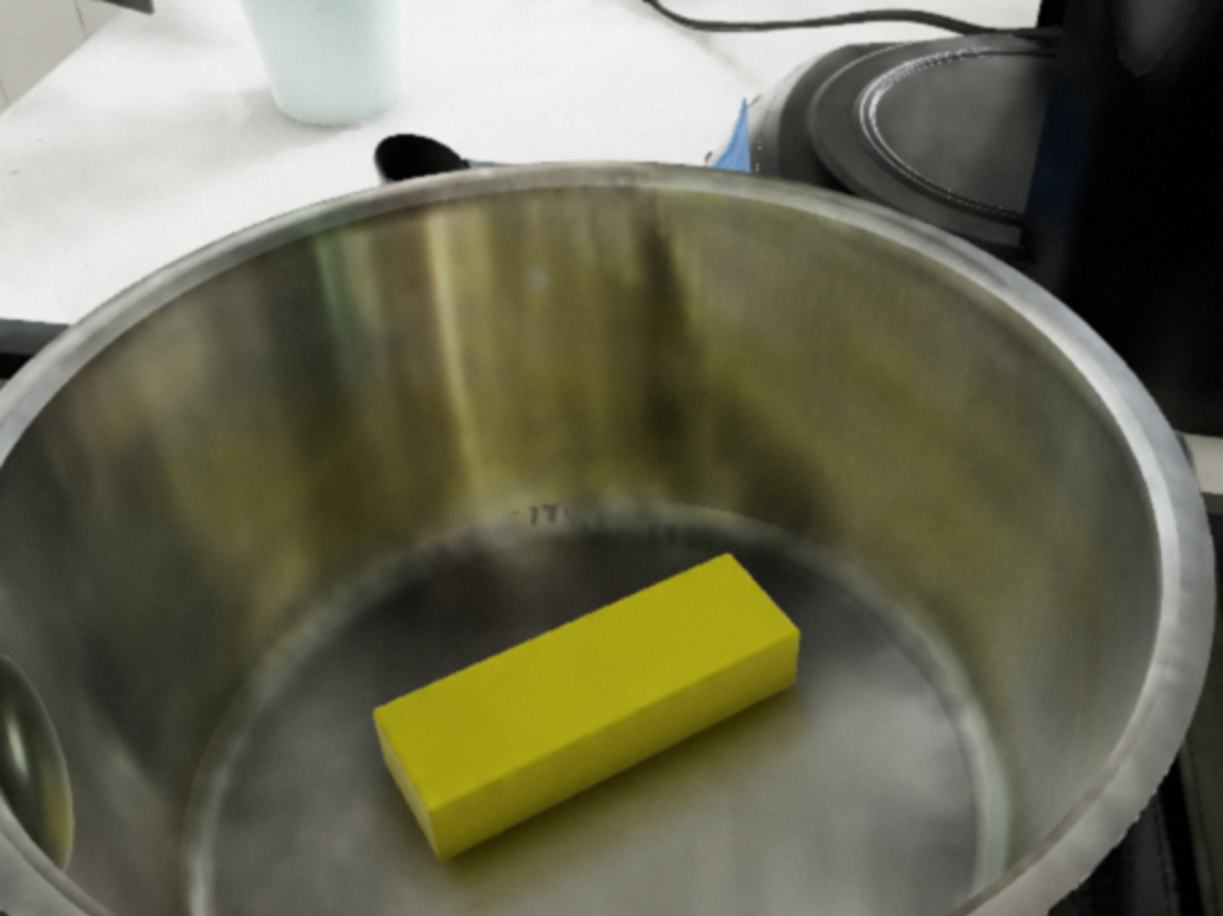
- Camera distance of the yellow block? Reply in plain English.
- About 25.2 centimetres from the camera.
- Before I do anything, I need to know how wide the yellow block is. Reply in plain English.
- That'd be about 3.2 centimetres.
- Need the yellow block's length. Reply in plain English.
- 8.4 centimetres.
